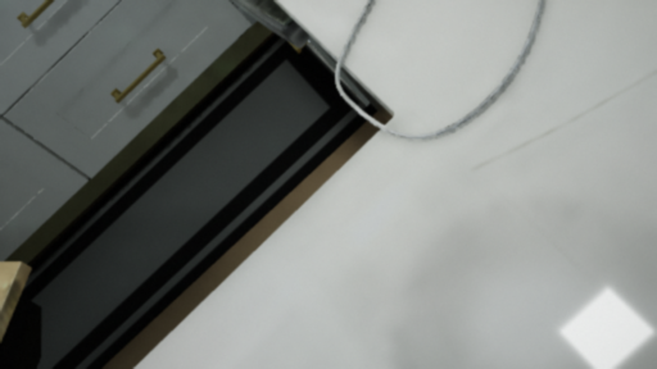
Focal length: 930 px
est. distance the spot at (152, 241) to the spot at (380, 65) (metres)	1.6
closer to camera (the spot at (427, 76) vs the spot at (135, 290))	spot at (427, 76)
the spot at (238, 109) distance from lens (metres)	2.2
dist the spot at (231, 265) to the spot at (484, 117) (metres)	1.4
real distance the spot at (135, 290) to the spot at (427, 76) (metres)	1.6
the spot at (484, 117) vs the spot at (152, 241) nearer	spot at (484, 117)
